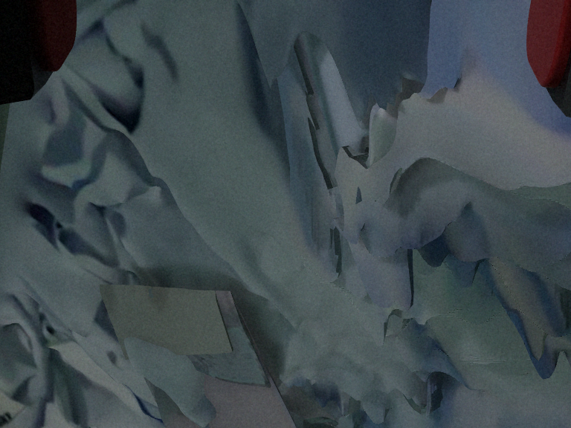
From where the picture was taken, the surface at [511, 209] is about 0.276 metres away.
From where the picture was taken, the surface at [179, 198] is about 0.375 metres away.
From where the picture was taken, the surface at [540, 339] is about 0.297 metres away.
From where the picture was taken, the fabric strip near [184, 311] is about 0.405 metres away.
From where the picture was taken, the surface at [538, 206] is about 0.273 metres away.
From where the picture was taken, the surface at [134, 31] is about 0.367 metres away.
